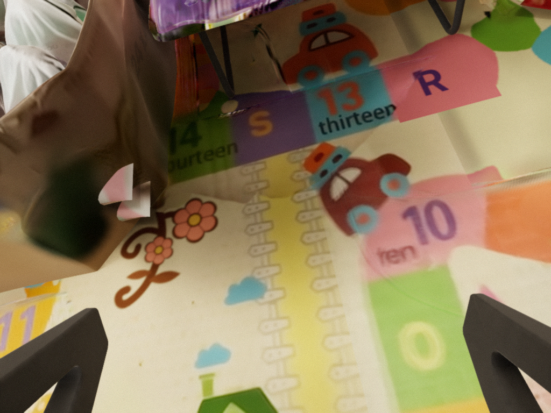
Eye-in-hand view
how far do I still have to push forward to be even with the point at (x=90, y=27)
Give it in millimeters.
391 mm

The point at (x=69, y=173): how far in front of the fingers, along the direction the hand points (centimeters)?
33.8 cm

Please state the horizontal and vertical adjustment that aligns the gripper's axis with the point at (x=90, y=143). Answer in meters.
0.212 m left; 0.077 m down

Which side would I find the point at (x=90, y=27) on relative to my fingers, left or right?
left

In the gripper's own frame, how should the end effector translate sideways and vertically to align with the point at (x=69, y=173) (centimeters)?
23.3 cm left; 10.4 cm down

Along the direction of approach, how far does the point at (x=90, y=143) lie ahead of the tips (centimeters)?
36.0 cm

